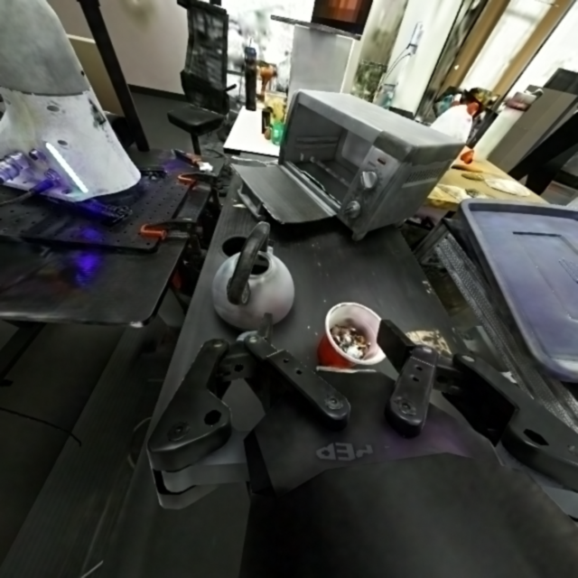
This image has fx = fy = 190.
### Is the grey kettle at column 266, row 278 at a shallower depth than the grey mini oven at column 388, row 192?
yes

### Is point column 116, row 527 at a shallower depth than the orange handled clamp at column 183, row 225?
yes

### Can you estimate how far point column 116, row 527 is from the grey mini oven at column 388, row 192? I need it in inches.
23.4 inches or so.

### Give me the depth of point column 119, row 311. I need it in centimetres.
Looks like 29.2 centimetres.

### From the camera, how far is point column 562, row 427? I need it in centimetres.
Depth: 6.8 centimetres.

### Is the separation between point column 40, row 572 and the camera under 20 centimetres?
no

